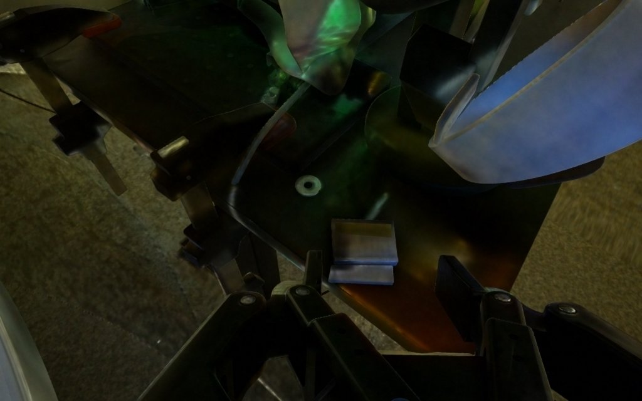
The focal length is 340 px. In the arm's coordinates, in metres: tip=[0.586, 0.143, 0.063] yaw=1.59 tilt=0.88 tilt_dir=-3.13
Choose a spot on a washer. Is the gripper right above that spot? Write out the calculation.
Washer: pixel (313, 189)
Spot straight below the gripper: (365, 296)
Error right in the image ≈ -0.034 m
Error up in the image ≈ 0.076 m
Image right, in the arm's axes = (cos(yaw), sin(yaw)) = (cos(1.59), sin(1.59)) = (-0.019, 1.000)
Image up, in the arm's axes = (-sin(yaw), cos(yaw)) = (-1.000, -0.019)
Move = error right × image right + error up × image up = -0.034 × (-0.019, 1.000) + 0.076 × (-1.000, -0.019) = (-0.075, -0.035) m
New position = tip + move = (0.586, 0.143) + (-0.075, -0.035) = (0.511, 0.108) m
Distance to move = √((-0.075)² + (-0.035)²) = 0.083 m
Lined up (within 0.02 m)? 0.083 ≥ 0.02, so no
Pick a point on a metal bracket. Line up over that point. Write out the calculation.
Metal bracket: pixel (363, 259)
Spot straight below the gripper: (365, 296)
Error right in the image ≈ -0.001 m
Error up in the image ≈ 0.020 m
Image right, in the arm's axes = (cos(yaw), sin(yaw)) = (cos(1.59), sin(1.59)) = (-0.019, 1.000)
Image up, in the arm's axes = (-sin(yaw), cos(yaw)) = (-1.000, -0.019)
Move = error right × image right + error up × image up = -0.001 × (-0.019, 1.000) + 0.020 × (-1.000, -0.019) = (-0.020, -0.001) m
New position = tip + move = (0.586, 0.143) + (-0.020, -0.001) = (0.566, 0.142) m
Distance to move = √((-0.020)² + (-0.001)²) = 0.02002 m
Already lined up (within 0.02 m)? 0.02002 ≥ 0.02, so no
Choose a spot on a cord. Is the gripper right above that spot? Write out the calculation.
Cord: pixel (245, 161)
Spot straight below the gripper: (365, 296)
Error right in the image ≈ -0.082 m
Error up in the image ≈ 0.089 m
Image right, in the arm's axes = (cos(yaw), sin(yaw)) = (cos(1.59), sin(1.59)) = (-0.019, 1.000)
Image up, in the arm's axes = (-sin(yaw), cos(yaw)) = (-1.000, -0.019)
Move = error right × image right + error up × image up = -0.082 × (-0.019, 1.000) + 0.089 × (-1.000, -0.019) = (-0.087, -0.084) m
New position = tip + move = (0.586, 0.143) + (-0.087, -0.084) = (0.499, 0.059) m
Distance to move = √((-0.087)² + (-0.084)²) = 0.121 m
Lined up (within 0.02 m)? 0.121 ≥ 0.02, so no
